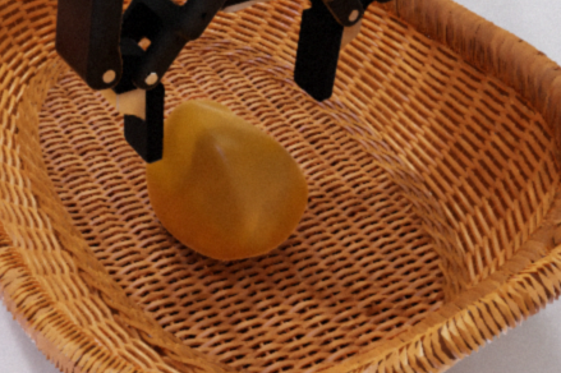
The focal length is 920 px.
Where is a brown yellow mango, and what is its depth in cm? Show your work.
Position in the image: (222, 159)
Edges: (183, 243), (260, 129)
Apparent size = sqrt((260 - 183)^2 + (243 - 129)^2) = 138 px
Real size: about 6.2 cm
Distance = focal length * real size / apparent size = 920 * 6.2 / 138 = 41.3 cm
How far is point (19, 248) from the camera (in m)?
0.402
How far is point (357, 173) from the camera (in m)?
0.485
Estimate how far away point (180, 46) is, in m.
0.343
